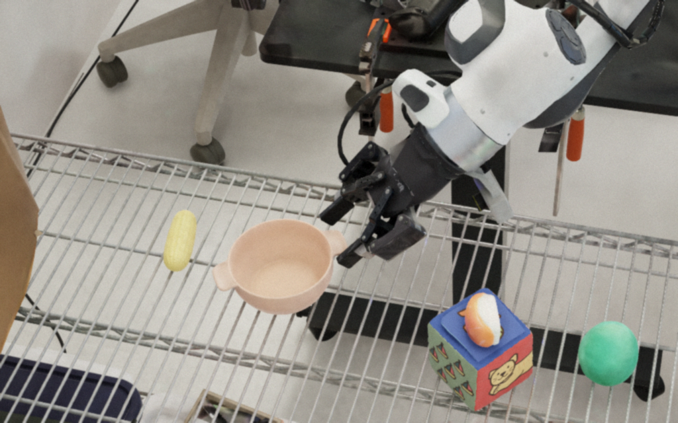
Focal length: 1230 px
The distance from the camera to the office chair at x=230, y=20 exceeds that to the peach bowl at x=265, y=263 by 3.9 ft.
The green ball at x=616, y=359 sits 4.2 ft from the camera.
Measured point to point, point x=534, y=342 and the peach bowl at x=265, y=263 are 2.7 ft apart.
